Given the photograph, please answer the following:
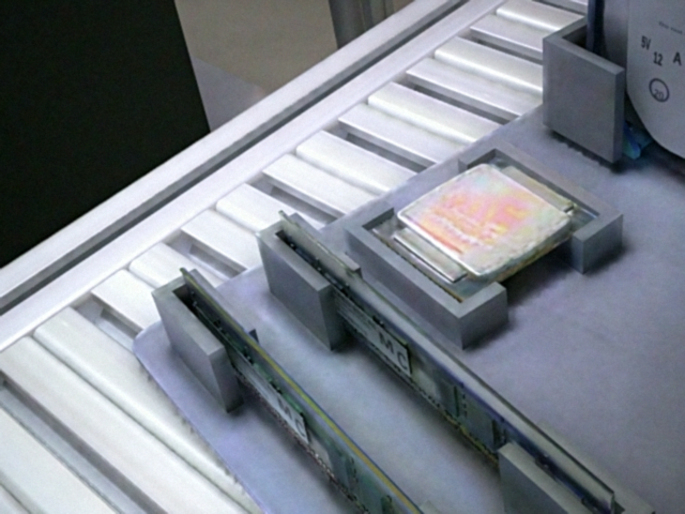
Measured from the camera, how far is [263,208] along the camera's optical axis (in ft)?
1.27

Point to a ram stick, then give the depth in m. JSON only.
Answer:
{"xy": [332, 450], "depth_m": 0.265}

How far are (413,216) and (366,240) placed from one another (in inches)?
0.65

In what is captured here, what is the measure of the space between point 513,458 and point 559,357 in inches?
2.41

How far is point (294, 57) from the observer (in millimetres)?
1816

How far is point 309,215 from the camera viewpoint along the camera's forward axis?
0.40 metres

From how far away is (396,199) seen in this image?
0.37m

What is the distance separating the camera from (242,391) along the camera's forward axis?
1.030 feet

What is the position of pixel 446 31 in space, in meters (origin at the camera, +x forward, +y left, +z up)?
(0.462, -0.044, 0.095)

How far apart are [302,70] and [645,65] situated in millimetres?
1470

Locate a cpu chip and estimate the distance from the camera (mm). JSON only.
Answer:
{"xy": [459, 247], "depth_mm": 325}

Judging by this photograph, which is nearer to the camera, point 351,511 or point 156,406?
point 351,511

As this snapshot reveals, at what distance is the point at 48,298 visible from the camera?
0.37m

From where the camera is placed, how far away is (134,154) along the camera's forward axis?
1235 millimetres

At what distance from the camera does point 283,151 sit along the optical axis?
0.41 meters

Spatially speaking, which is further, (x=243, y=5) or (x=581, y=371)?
(x=243, y=5)

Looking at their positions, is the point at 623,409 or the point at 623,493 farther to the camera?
the point at 623,409

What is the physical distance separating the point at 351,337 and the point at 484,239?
0.05 meters

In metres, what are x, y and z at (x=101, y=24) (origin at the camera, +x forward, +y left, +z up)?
(1.135, 0.251, 0.242)
